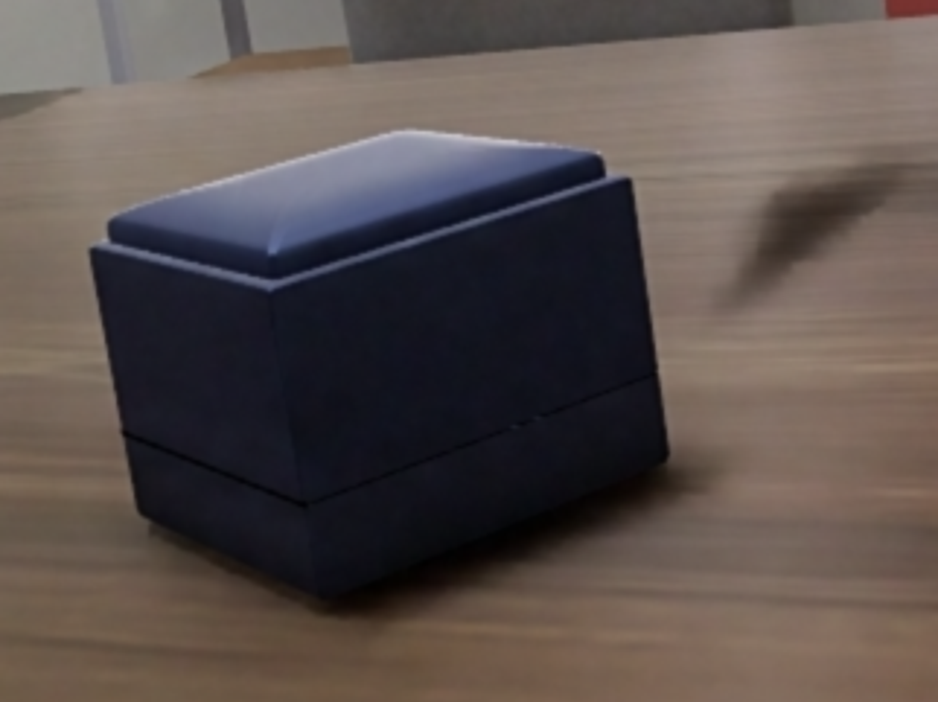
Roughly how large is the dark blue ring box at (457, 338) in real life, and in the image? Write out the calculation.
Physical size ≈ 8.7 cm
Endpoints: (119, 432), (646, 286)
Size in the image = √((646 - 119)² + (432 - 286)²) = 547 px
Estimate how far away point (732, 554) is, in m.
0.30
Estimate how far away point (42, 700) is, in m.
0.29
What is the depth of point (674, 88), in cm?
66.0
